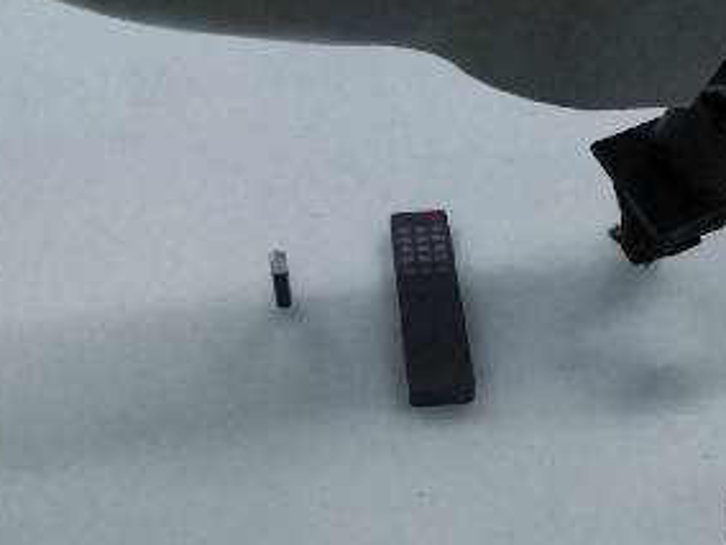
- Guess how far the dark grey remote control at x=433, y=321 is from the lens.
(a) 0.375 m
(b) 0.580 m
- (b)
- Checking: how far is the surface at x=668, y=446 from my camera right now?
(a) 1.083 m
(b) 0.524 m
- (b)
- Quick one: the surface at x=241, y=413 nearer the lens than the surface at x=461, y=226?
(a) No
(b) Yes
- (b)
